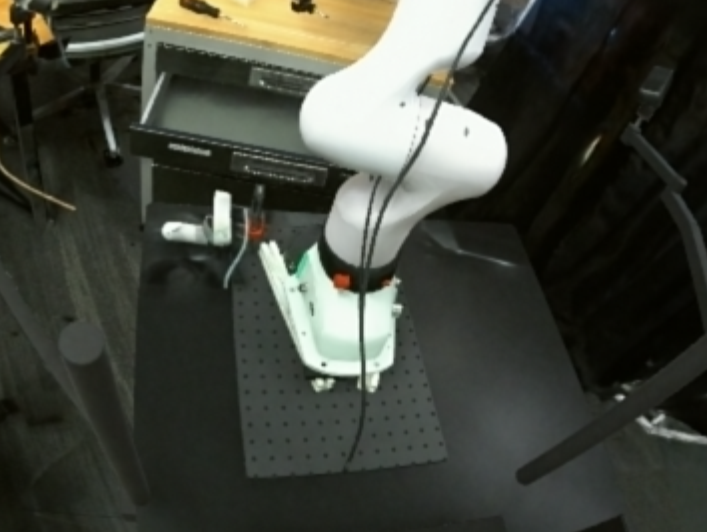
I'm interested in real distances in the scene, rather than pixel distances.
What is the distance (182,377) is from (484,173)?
1.699 ft

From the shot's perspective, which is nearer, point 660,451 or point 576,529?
point 576,529

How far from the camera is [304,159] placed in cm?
113.2

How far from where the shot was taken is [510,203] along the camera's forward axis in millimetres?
1913

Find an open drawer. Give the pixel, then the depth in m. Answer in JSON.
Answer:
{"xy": [222, 67], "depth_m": 1.168}

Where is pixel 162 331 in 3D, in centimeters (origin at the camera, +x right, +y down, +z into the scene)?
(-29.4, 10.6, 83.3)

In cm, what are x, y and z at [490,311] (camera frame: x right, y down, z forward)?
(25.4, 8.8, 102.8)

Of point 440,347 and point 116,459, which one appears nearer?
point 116,459

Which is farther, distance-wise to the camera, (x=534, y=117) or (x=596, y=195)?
(x=534, y=117)

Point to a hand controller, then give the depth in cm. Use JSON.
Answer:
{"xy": [212, 235], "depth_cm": 90.2}

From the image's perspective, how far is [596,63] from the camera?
1.449 metres

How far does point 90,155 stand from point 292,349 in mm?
1476

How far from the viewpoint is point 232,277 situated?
0.913m

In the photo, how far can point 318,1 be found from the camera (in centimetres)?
128.4

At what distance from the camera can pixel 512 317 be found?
103.3 cm

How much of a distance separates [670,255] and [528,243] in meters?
0.618

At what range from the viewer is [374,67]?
58.2cm

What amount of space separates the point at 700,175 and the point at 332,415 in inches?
46.59

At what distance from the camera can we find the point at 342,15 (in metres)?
1.271
